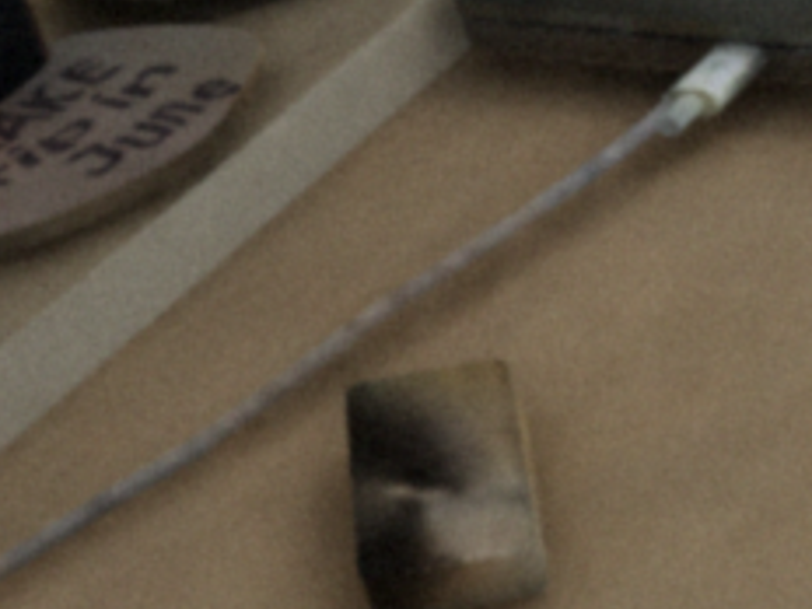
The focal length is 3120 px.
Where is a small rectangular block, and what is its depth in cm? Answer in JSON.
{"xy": [432, 558], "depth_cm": 49.9}
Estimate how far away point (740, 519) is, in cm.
50.8
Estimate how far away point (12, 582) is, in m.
0.539
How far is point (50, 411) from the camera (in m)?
0.587
